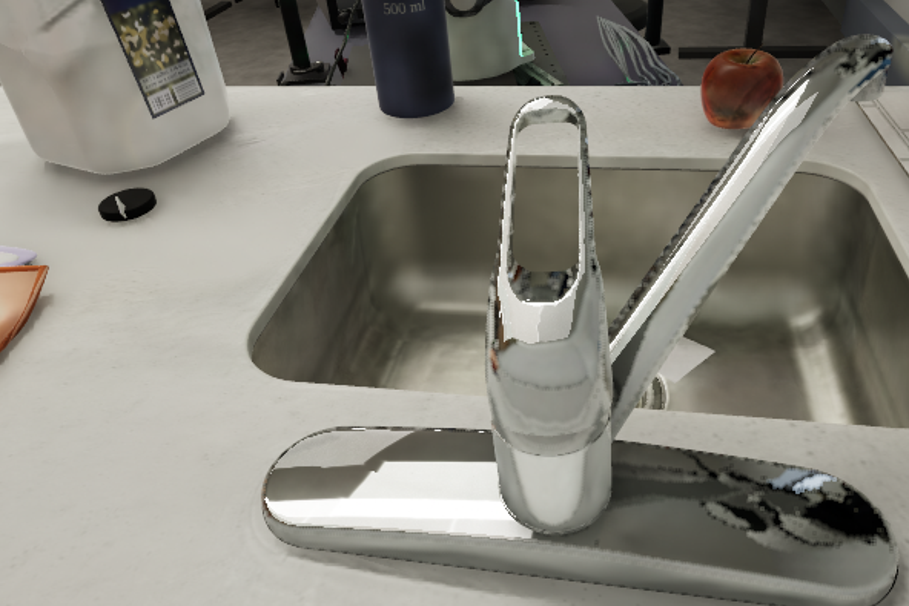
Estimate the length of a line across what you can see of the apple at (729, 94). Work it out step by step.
True span ≈ 6.9 cm
Edge pixels: (708, 121), (764, 52)
Span in the image = √((764 - 708)² + (121 - 52)²) = 89 px
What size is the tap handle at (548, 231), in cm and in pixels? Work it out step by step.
True span ≈ 13.8 cm
Edge pixels: (548, 95), (548, 455)
Span in the image = 455 - 95 = 360 px
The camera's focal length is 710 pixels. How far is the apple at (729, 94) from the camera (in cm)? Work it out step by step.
Distance from the camera = focal length · true span / span in the image = 710 · 6.9 / 89 = 55.0 cm
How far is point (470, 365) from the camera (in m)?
0.587
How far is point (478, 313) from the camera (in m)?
0.642
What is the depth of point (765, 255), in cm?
59.7
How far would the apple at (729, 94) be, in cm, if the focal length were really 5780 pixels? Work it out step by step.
Distance from the camera = focal length · true span / span in the image = 5780 · 6.9 / 89 = 448.1 cm
